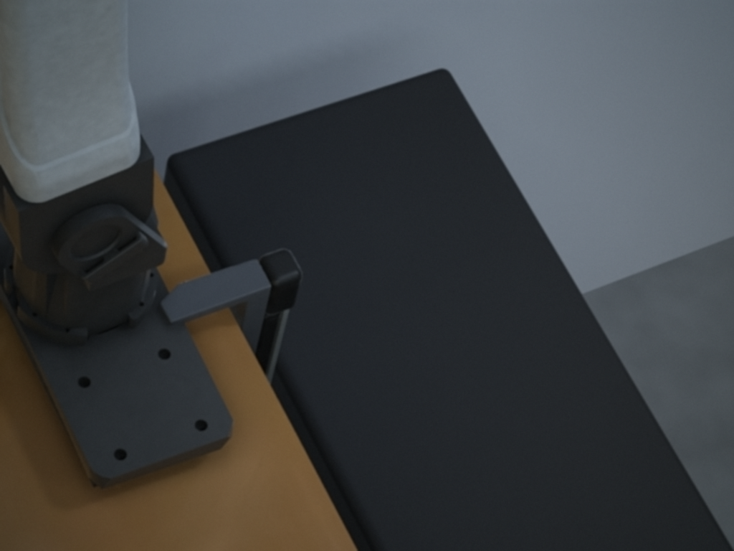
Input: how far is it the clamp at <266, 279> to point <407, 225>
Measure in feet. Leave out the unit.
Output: 0.6
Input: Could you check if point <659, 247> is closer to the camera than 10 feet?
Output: Yes.
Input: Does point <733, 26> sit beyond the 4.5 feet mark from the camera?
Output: Yes.
